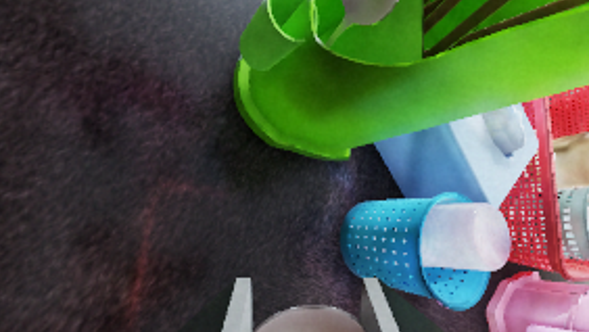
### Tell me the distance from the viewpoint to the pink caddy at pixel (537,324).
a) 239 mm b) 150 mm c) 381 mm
c) 381 mm

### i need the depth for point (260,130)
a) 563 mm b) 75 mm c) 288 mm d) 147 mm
c) 288 mm

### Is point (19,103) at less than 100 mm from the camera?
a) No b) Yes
a) No

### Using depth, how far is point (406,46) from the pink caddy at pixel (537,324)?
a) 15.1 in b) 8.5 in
a) 15.1 in

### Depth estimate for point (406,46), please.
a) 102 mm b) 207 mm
b) 207 mm

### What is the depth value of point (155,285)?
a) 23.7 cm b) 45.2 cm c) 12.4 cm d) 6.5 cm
a) 23.7 cm

